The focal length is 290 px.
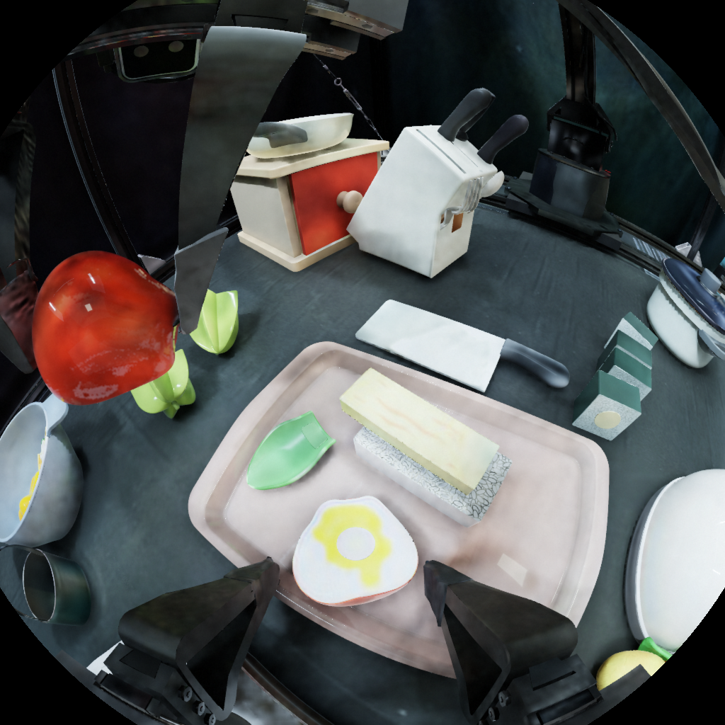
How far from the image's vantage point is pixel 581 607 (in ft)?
0.262

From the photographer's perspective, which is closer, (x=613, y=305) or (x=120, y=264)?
(x=120, y=264)

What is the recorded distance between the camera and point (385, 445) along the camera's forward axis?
14.0cm

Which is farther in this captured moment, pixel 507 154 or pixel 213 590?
pixel 507 154

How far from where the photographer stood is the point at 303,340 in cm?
22.2

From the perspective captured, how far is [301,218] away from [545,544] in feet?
1.027

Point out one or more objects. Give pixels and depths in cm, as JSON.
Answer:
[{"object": "white knife", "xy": [418, 337], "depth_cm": 21.0}, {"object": "red tomato", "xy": [115, 312], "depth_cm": 5.6}]

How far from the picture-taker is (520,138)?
43.4 cm

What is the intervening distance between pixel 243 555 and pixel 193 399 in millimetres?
116

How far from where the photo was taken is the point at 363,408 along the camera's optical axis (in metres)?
0.139

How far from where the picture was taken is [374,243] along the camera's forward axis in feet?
0.907

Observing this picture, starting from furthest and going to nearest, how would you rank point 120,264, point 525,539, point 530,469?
point 530,469
point 525,539
point 120,264

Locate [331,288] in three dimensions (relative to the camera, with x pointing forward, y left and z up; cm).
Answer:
(26.3, 2.8, 6.8)

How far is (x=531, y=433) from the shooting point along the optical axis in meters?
0.153

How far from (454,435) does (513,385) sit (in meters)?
0.086

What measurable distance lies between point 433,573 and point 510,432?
98mm

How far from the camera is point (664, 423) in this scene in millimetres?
144

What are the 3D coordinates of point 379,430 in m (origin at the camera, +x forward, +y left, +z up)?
(0.135, -0.008, -0.032)
